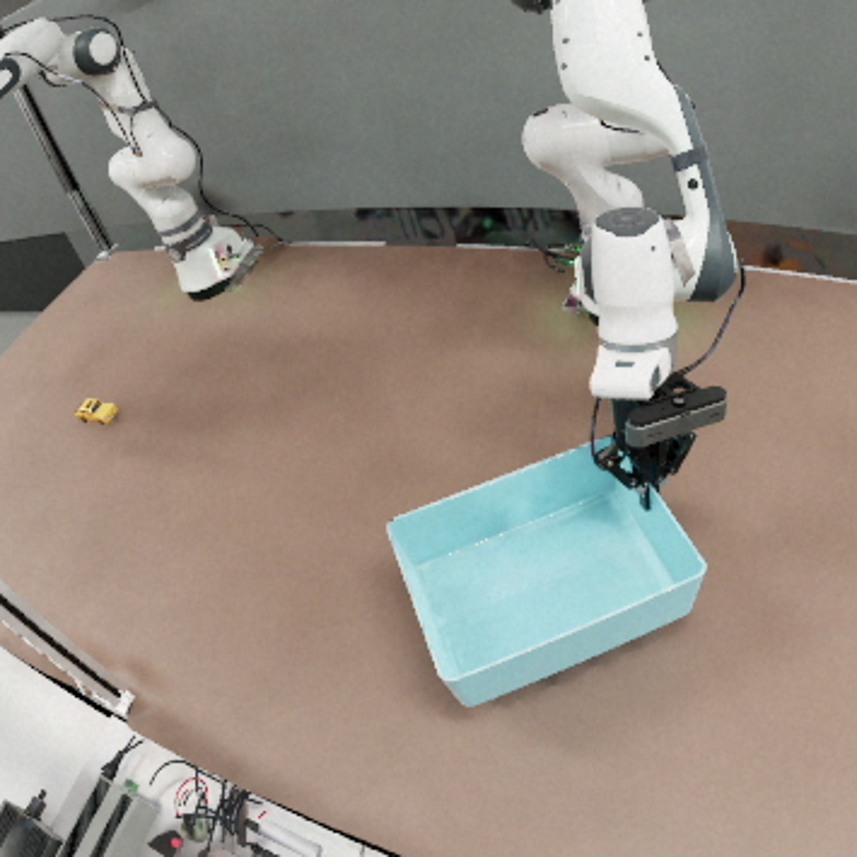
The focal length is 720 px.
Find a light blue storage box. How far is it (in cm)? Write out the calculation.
Pixel: (575, 587)
Edge pixels: (417, 618), (673, 518)
Apparent size = √((673 - 417)² + (618 - 518)²) = 275 px
Physical size ≈ 33.0 cm
Depth = focal length × physical size / apparent size = 720 × 33.0 / 275 = 86.4 cm
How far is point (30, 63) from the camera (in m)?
1.019
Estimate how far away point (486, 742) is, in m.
0.835
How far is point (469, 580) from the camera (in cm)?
92.8
